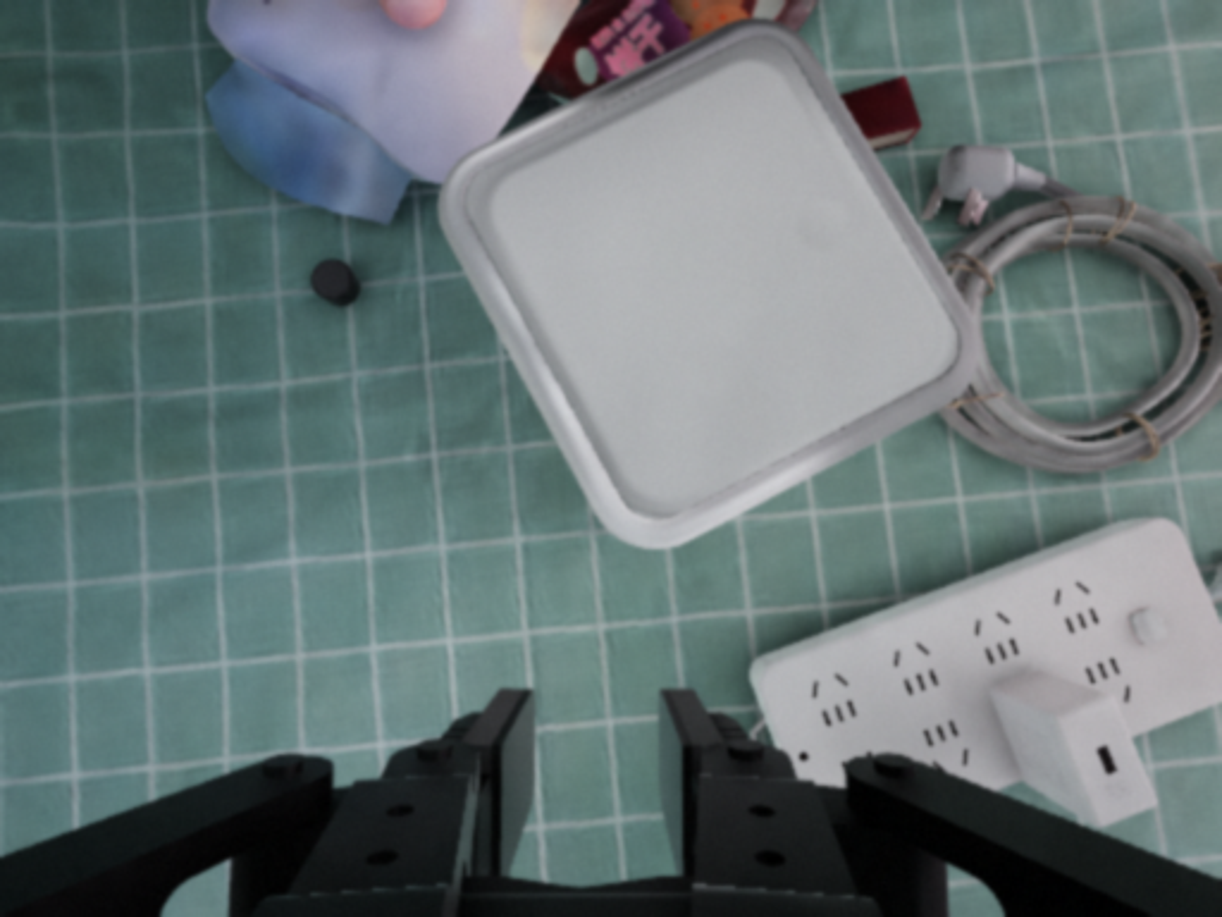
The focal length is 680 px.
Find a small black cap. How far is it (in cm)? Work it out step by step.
Position in the image: (344, 292)
Opposite edges: (317, 265), (352, 300)
Span in the image = √((352 − 317)² + (300 − 265)²) = 49 px
Physical span ≈ 2.4 cm
Depth = focal length × physical span / span in the image = 680 × 2.4 / 49 = 33.3 cm
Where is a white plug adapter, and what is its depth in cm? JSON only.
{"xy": [1079, 743], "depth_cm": 27.4}
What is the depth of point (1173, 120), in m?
0.378
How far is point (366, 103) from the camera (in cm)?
31.7
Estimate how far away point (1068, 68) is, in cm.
38.0
